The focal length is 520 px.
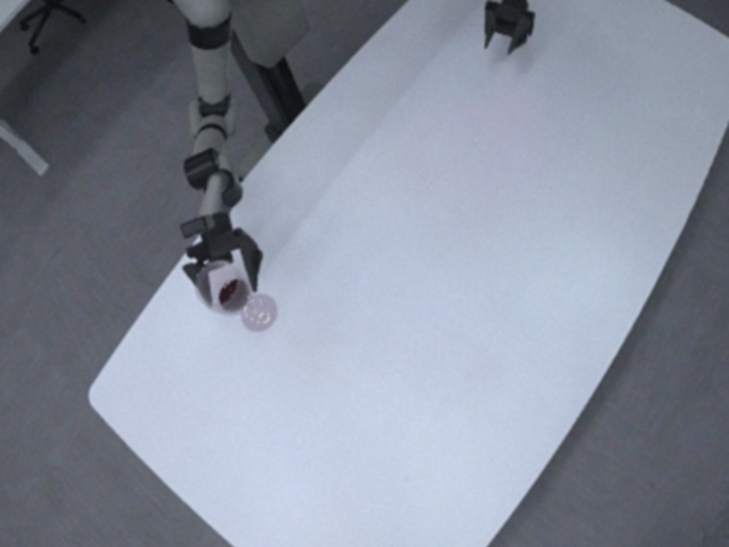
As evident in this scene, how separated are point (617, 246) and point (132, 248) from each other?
179.8 centimetres

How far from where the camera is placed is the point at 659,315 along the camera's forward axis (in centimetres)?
160.2

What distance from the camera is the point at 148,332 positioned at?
1.010m

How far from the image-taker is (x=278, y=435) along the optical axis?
90.7cm

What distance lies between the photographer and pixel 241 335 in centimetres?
97.7

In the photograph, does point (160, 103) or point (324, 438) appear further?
point (160, 103)

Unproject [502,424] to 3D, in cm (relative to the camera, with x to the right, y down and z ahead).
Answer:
(24.1, 26.2, 85.5)

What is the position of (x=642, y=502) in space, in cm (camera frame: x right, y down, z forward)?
(91.7, 73.9, 141.9)

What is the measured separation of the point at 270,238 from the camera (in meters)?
1.032

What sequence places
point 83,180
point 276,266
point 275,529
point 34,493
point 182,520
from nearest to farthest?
point 275,529, point 276,266, point 182,520, point 34,493, point 83,180

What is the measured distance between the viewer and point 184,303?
101.7 cm

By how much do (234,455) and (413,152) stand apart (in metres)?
0.693

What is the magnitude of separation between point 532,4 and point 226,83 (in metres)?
0.767

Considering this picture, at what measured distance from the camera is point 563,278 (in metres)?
0.919

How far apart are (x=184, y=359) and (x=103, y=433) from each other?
43.79 inches

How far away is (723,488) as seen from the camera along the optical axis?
1.376 meters

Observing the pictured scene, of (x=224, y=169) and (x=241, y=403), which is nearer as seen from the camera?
(x=224, y=169)
